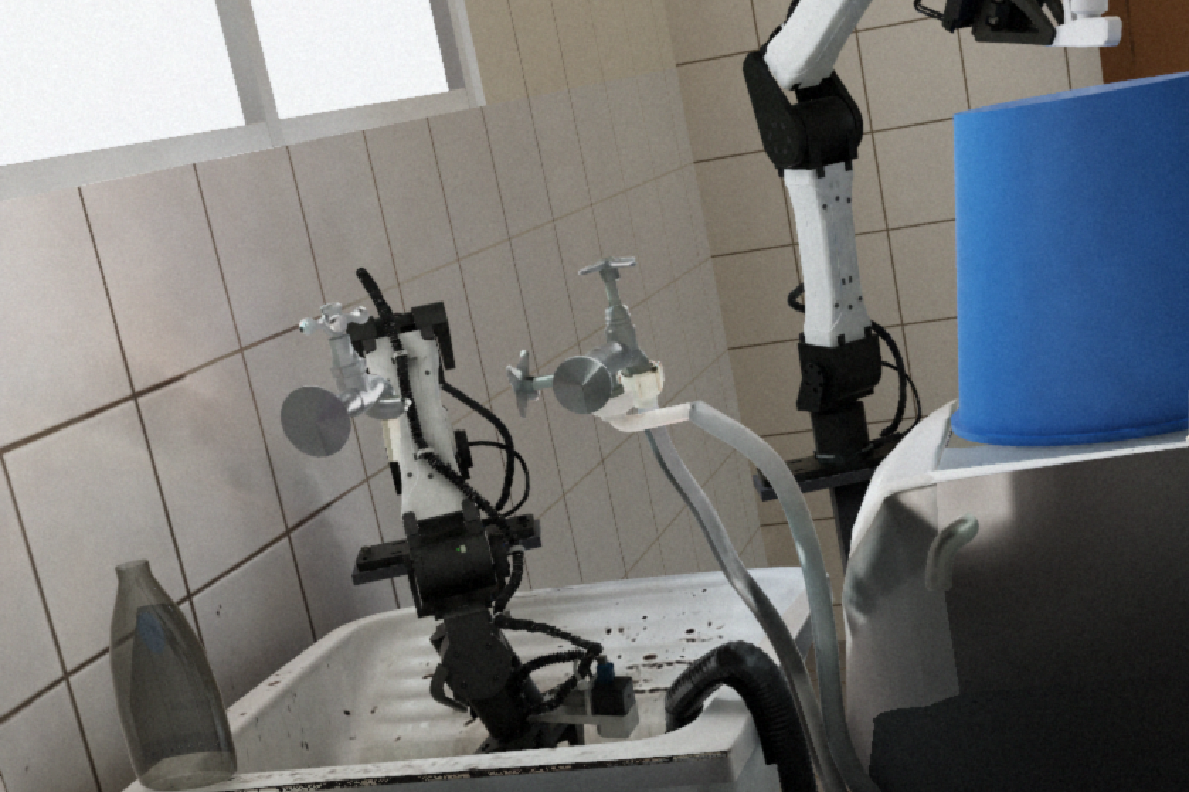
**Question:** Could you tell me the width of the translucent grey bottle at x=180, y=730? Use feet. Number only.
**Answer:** 0.3

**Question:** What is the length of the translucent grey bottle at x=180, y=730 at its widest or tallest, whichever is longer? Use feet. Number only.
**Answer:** 0.6

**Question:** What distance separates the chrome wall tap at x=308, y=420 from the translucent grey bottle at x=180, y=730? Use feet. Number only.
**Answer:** 1.0

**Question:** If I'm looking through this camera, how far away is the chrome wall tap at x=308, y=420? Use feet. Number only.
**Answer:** 4.0

